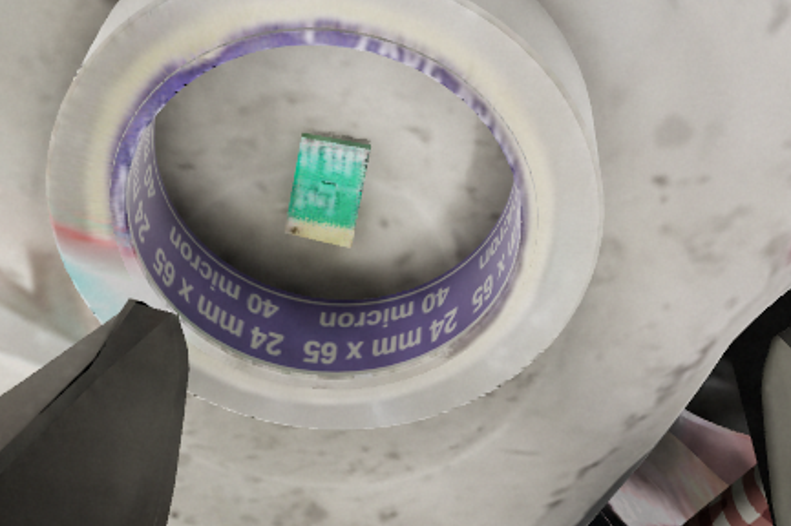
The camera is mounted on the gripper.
If I'm looking through this camera, how far away is pixel (536, 236)? The depth is 0.248 m.
Tell me if the tool tip is pointed at pixel (536, 236) with no more than 0.04 m of miss. (Y/N) N
How far is it, along the gripper's heading, from the fingertips to pixel (234, 320)? 0.070 m along the approach axis.
Where is pixel (234, 320) left-right relative to the gripper fingers, and how far? Looks like 0.043 m to the left.
